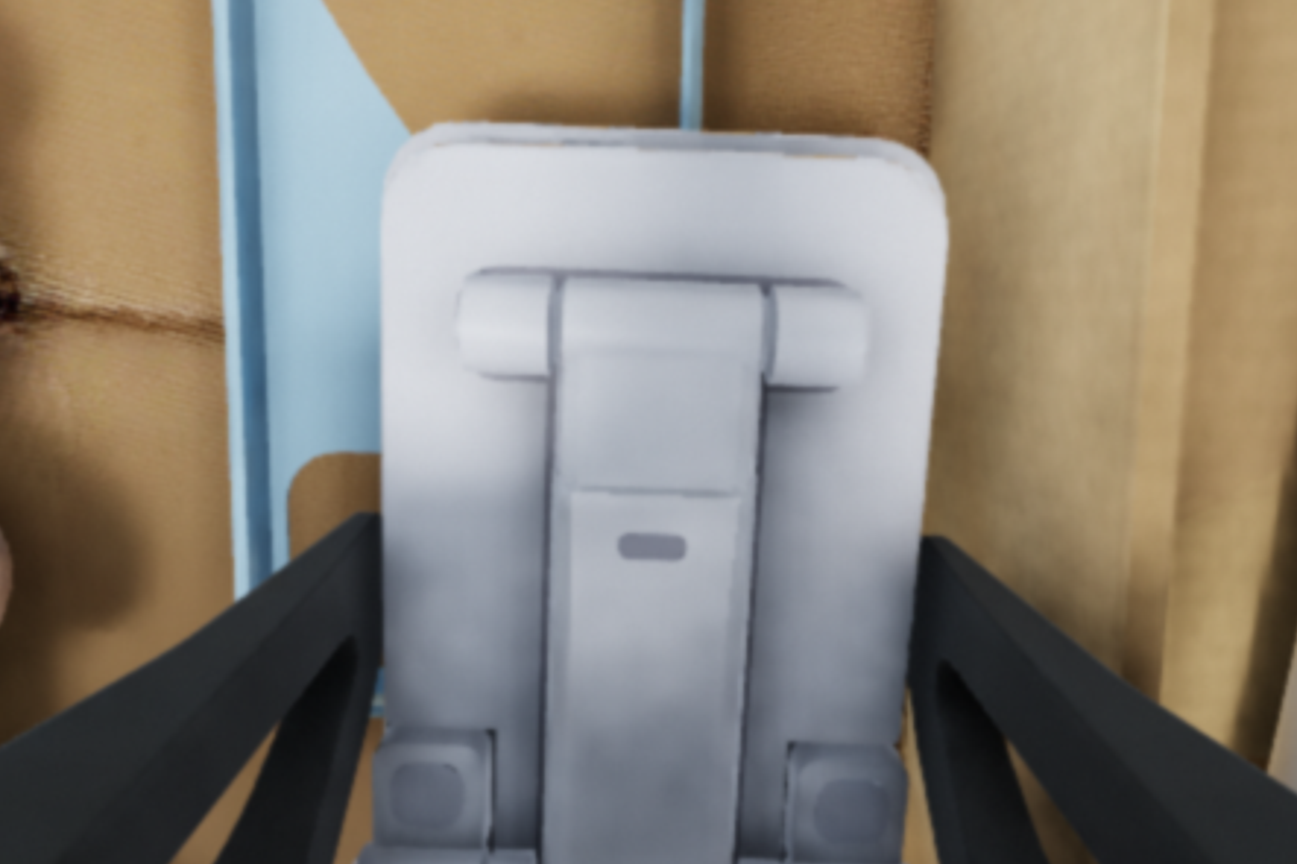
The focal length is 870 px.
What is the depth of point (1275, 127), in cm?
9.1
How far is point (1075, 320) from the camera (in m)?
0.092
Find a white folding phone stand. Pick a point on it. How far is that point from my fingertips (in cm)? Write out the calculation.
Where the fingertips would meet: pixel (648, 559), depth ≈ 11.1 cm
White folding phone stand: pixel (677, 373), depth ≈ 9.3 cm
Ahead = object depth - fingertip depth = 9.3 - 11.1 = -1.8 cm
Right of the fingertips ≈ 0.3 cm
Down from the fingertips ≈ -2.3 cm
Total distance = sqrt(ahead^2 + right^2 + down^2) = sqrt((-1.8)^2 + 0.3^2 + (-2.3)^2) = 2.9 cm
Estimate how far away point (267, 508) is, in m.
0.146
